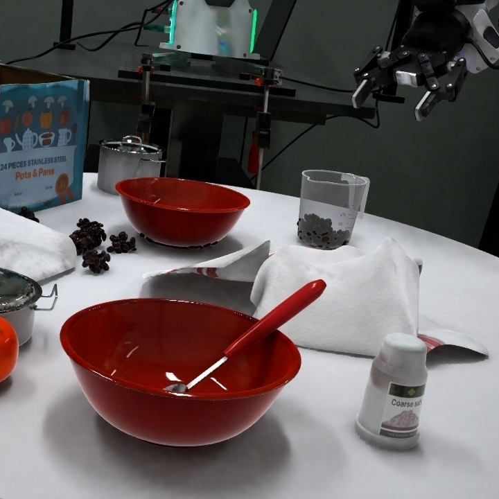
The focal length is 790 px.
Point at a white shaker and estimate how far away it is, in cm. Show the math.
Location: (402, 353)
Opposite edges: (383, 447), (405, 334)
Apparent span = √((405 − 383)² + (447 − 334)²) = 115 px
Real span ≈ 7.9 cm
Depth = focal length × real span / apparent span = 790 × 7.9 / 115 = 54.3 cm
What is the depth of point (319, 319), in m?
0.70
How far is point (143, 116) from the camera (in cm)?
128.5
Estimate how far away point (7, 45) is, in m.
2.45
